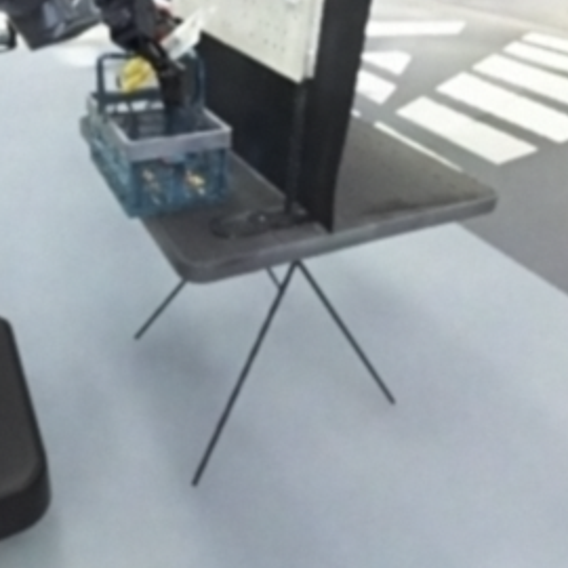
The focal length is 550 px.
Question: I'm wondering how far the spot at (465, 190) is from the blue basket seen at (137, 198). In mm, please. Number only.
Answer: 718

Question: Judging from the image, how far is the spot at (236, 169) from the spot at (373, 226)? In mm, please. Number only.
Answer: 345

Question: I need to know: is the blue basket seen at (137, 198) over 500 mm from the camera? True or false?
Answer: true

Question: Distance of the spot at (198, 253) from the lens? In mm, please. Number only.
Answer: 920

Question: For this image, determine the depth of the spot at (465, 190). In mm, please. Number only.
Answer: 1226

Question: Is the camera more than 510 mm away from the spot at (373, 226)? True or false?
Answer: true

Question: Any idea how far the spot at (198, 253) is from the spot at (333, 236)? In mm, please. Number only.
Answer: 253

